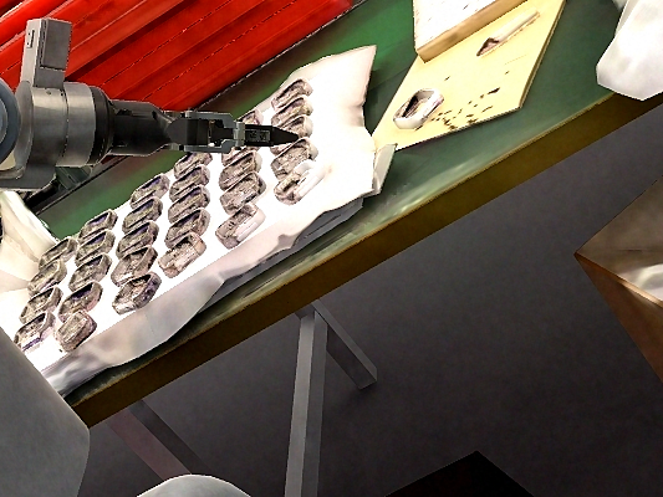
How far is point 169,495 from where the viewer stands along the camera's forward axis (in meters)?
0.62

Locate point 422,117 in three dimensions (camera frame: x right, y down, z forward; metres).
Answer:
(0.089, -0.128, 1.194)

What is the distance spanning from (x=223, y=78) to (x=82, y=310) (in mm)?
544

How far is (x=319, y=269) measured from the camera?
111.3 centimetres

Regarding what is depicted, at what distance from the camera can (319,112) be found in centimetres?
129.0

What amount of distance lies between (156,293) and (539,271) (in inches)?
48.73

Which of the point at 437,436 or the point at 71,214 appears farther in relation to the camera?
the point at 437,436

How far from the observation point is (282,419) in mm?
2457

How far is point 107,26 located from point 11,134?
1.854ft

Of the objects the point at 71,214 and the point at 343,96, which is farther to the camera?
the point at 71,214

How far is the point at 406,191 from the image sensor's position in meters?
1.11

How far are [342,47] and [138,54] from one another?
0.999 feet

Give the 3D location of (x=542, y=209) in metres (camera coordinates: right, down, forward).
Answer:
(0.424, -0.079, 2.452)

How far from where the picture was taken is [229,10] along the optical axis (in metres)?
1.61

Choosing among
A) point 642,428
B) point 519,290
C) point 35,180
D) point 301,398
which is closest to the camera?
point 35,180

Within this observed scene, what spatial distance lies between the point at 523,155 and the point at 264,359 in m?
1.71

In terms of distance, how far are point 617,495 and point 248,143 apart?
904 mm

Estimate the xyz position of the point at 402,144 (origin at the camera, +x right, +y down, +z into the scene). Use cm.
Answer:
(6.9, -10.1, 118.9)

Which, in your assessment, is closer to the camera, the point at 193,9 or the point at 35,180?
the point at 35,180

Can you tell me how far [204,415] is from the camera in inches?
105.08

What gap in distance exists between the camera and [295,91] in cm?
137.6

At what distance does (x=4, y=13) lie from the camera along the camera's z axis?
163.7cm

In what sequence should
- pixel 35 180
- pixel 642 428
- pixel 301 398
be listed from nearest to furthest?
pixel 35 180 < pixel 642 428 < pixel 301 398
